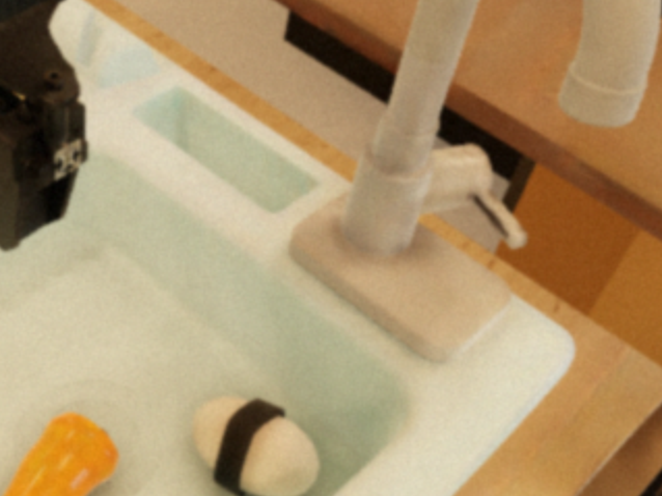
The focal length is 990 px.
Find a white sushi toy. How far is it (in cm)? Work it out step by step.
Location: (254, 428)
Edge pixels: (195, 444), (315, 451)
Span in pixels = sqrt((315 - 195)^2 + (451 - 444)^2) = 120 px
Actual span: about 4.8 cm
Depth = focal length * actual span / span in pixels = 990 * 4.8 / 120 = 39.6 cm
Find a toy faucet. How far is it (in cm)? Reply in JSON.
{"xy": [447, 314], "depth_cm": 38.5}
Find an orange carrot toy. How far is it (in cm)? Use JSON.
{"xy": [54, 488], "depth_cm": 36.9}
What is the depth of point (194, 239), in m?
0.432
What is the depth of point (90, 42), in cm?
49.0
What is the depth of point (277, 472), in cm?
38.0
